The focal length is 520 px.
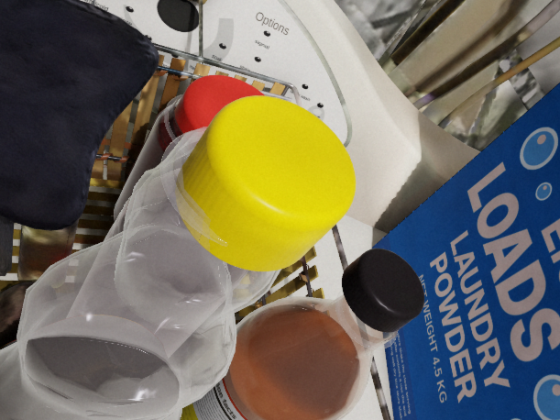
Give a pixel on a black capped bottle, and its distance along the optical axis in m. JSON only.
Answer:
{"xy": [288, 387], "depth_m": 0.209}

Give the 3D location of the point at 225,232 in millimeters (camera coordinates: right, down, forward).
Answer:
(-11, 4, 102)

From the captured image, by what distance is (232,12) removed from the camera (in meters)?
0.405

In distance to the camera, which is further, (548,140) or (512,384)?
(548,140)

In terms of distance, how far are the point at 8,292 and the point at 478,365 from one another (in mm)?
287

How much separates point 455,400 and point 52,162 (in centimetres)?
29.0

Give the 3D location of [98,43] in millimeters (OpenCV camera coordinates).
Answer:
(-112, -102, 318)

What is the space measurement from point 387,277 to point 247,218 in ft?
0.347

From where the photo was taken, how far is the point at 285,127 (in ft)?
0.367

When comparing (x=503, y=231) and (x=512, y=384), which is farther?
(x=503, y=231)

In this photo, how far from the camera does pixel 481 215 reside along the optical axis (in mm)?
377

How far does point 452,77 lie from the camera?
0.849 metres

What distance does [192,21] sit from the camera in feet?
1.322

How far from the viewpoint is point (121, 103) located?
0.311 metres

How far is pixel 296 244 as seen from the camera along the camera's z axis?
0.105 meters

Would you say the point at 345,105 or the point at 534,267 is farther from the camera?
the point at 345,105

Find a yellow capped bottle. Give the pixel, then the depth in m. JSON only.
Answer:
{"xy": [148, 353], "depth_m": 0.134}

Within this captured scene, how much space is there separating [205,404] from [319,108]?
28.3 cm

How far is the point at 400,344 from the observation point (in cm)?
41.2
